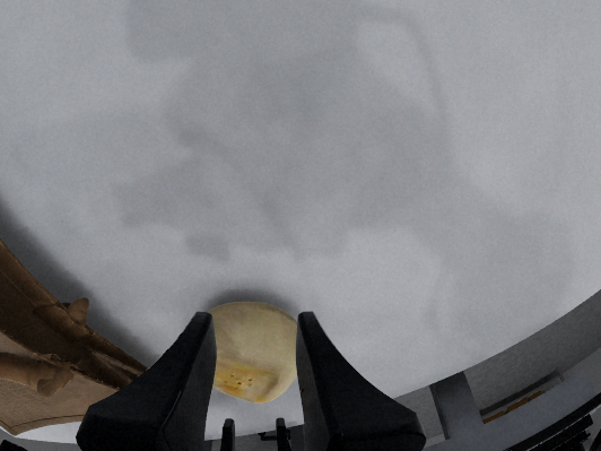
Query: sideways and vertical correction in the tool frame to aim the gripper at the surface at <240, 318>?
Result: left 1.0 cm; down 2.1 cm
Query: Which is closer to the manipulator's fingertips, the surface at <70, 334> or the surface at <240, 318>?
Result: surface at <240, 318>
